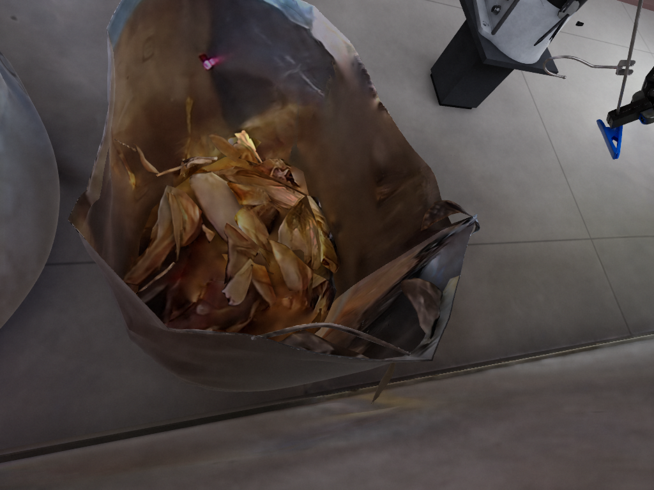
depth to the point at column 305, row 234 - 49.4 cm
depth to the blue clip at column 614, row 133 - 45.4 cm
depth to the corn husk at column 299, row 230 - 49.3 cm
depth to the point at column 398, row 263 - 35.3 cm
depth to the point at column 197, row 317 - 42.8 cm
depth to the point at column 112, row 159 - 34.0 cm
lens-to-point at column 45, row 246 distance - 42.5 cm
